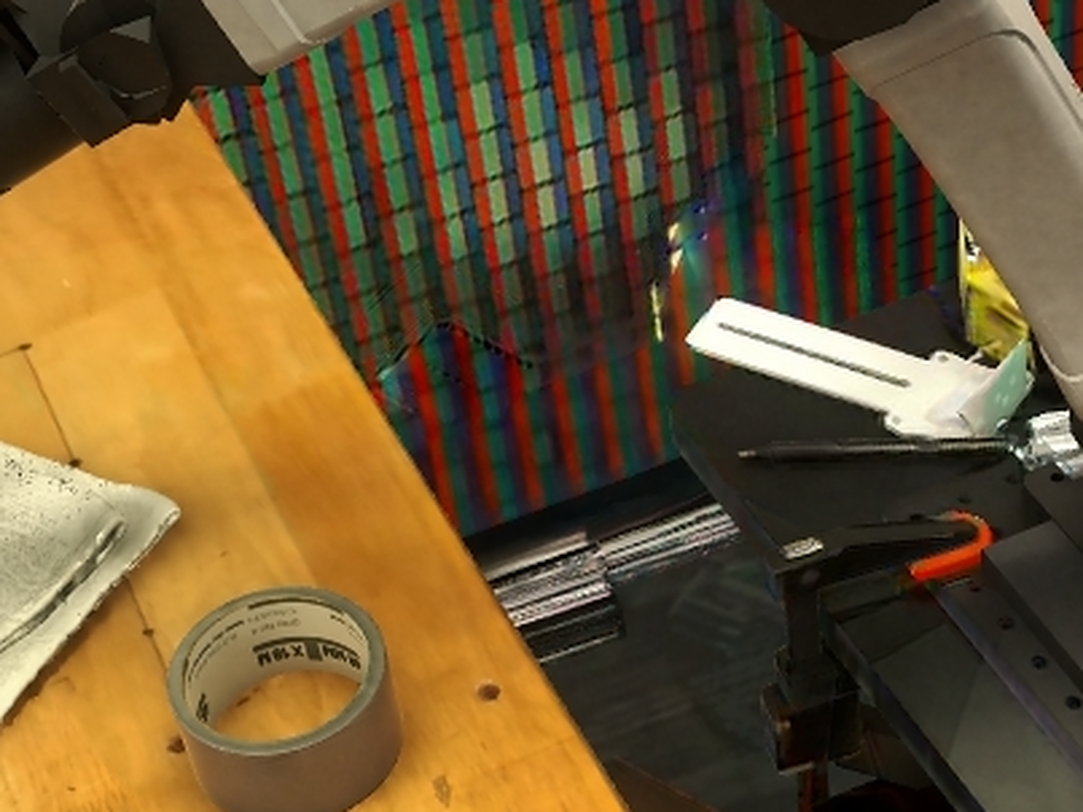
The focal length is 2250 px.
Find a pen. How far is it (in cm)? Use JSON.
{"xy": [990, 450], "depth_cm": 105.6}
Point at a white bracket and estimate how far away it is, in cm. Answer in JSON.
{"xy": [941, 399], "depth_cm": 109.1}
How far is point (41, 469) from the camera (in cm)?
108.0
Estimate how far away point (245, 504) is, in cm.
105.2
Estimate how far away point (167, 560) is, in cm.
103.1
